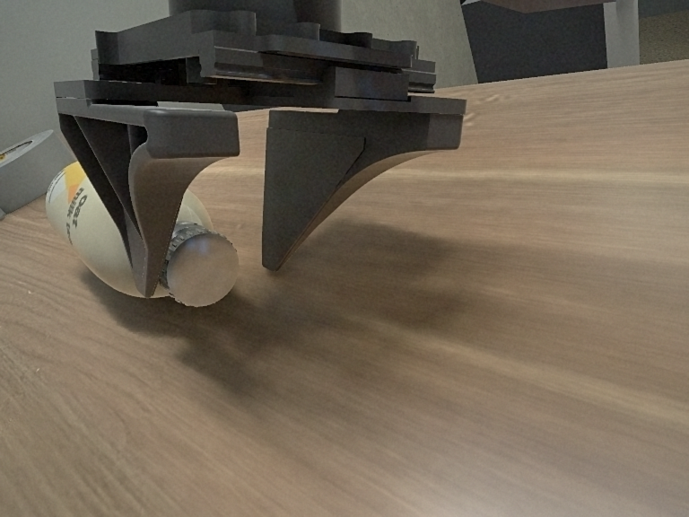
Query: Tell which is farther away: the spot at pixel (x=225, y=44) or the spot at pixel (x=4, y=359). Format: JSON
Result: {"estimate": "spot at pixel (x=4, y=359)"}
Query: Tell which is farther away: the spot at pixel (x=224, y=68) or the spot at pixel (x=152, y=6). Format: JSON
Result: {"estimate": "spot at pixel (x=152, y=6)"}
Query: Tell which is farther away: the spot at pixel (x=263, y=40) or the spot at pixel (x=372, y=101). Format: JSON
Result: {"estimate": "spot at pixel (x=372, y=101)"}
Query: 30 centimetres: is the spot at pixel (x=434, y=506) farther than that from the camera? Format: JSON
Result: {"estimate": false}
